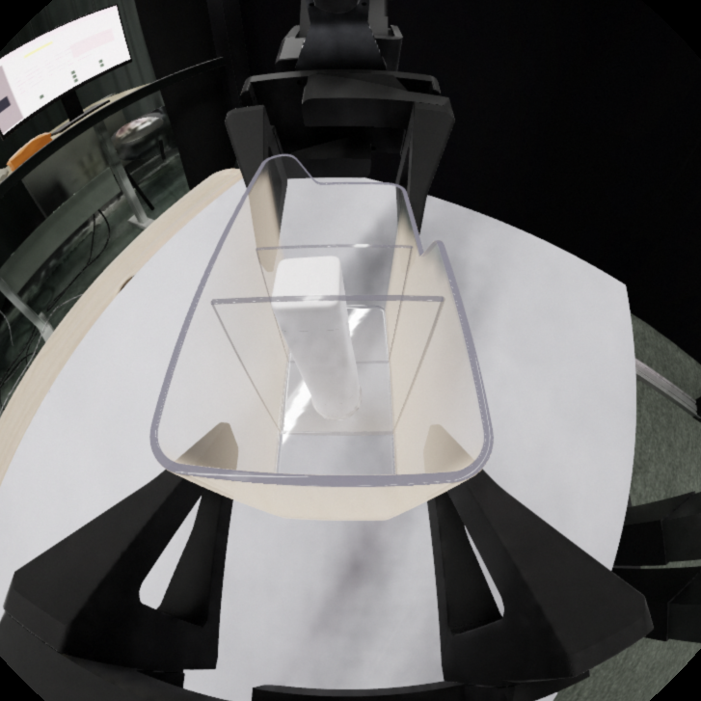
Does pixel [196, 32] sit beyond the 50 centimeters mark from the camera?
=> yes
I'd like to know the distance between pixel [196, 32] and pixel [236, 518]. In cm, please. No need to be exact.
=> 135
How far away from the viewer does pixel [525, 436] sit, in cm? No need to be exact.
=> 19
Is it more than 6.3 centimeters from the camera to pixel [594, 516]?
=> yes
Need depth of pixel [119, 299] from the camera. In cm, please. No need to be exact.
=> 26
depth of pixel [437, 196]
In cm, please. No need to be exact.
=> 105
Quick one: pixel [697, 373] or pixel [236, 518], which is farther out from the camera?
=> pixel [697, 373]
